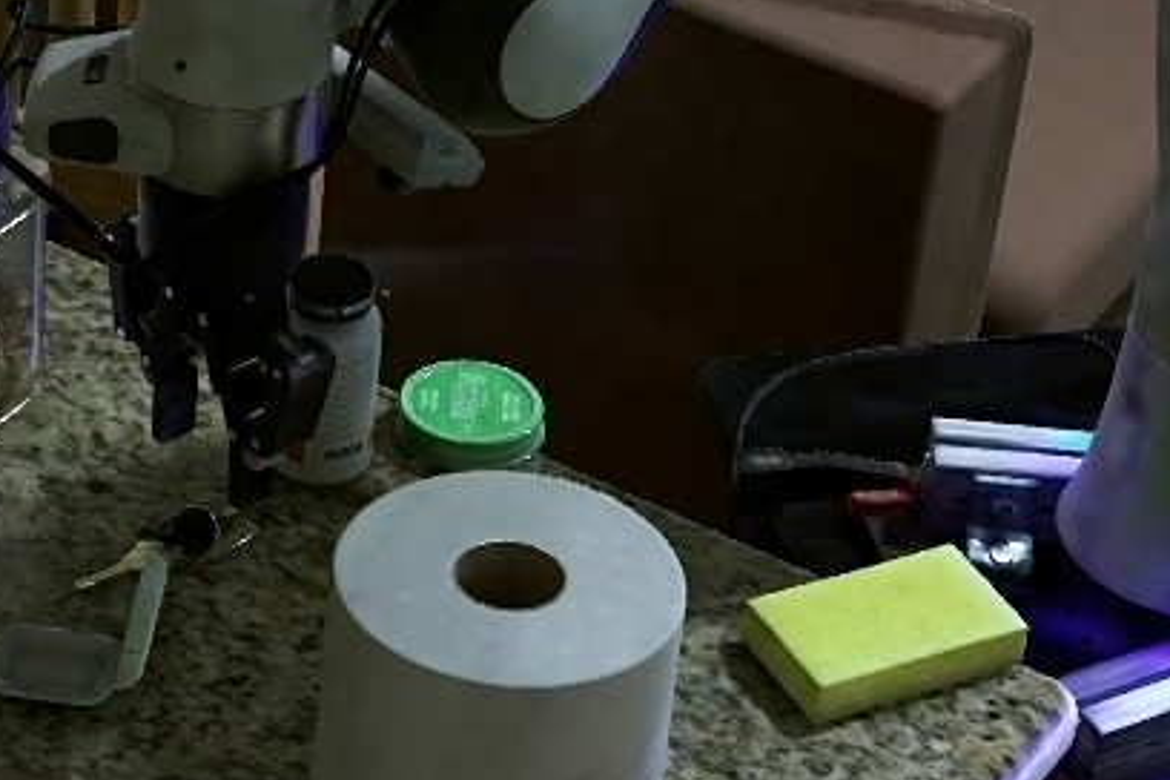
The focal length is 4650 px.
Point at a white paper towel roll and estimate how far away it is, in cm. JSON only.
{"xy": [488, 749], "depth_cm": 169.6}
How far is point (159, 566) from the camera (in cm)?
205.3
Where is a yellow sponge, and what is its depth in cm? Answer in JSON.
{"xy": [844, 666], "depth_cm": 210.7}
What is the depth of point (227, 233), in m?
2.018
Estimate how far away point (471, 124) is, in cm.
194.4
